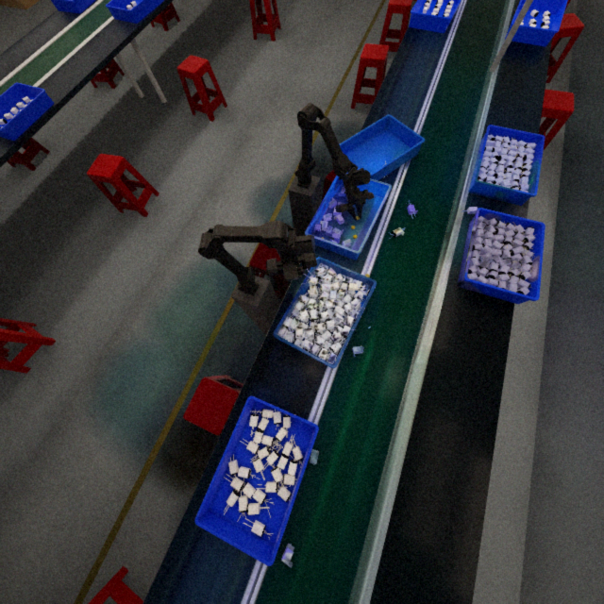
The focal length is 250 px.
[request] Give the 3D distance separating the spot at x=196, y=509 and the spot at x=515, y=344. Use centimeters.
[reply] 205 centimetres
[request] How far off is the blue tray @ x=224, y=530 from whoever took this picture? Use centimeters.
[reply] 83 centimetres
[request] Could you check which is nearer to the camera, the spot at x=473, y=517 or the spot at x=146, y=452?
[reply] The spot at x=473, y=517
